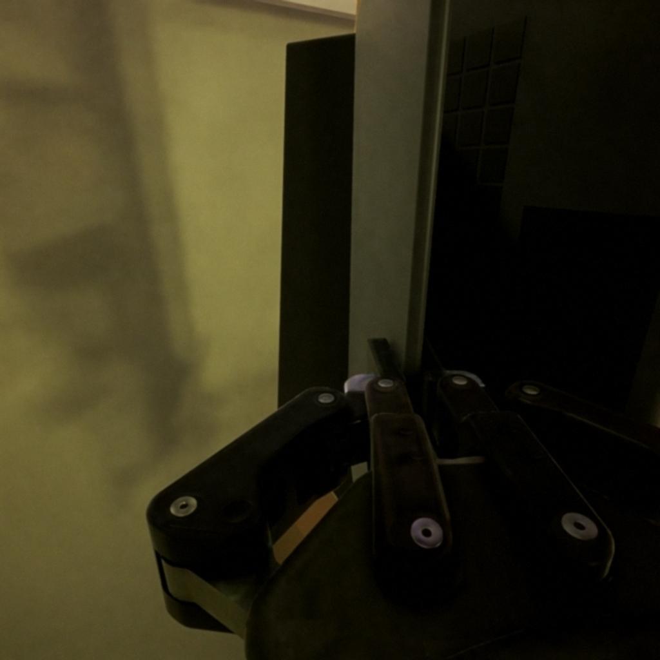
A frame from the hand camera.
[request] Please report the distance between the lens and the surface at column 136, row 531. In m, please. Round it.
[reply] 1.35
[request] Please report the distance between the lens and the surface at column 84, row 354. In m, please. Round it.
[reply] 1.11
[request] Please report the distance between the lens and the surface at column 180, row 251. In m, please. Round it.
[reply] 1.15
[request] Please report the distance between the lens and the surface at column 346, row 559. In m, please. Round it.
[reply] 0.07
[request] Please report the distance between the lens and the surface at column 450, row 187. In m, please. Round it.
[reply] 0.25
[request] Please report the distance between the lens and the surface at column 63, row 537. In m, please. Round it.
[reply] 1.24
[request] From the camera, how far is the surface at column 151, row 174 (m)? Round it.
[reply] 1.06
